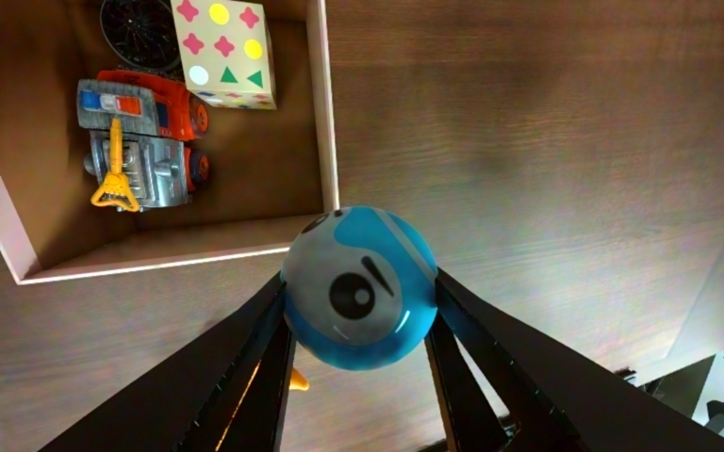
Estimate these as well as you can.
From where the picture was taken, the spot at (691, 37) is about 33.3cm away.
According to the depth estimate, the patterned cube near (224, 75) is 16.7cm from the camera.
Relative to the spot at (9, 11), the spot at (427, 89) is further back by 12.0cm.
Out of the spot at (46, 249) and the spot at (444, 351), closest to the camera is the spot at (444, 351).
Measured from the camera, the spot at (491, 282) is 35.6cm away.
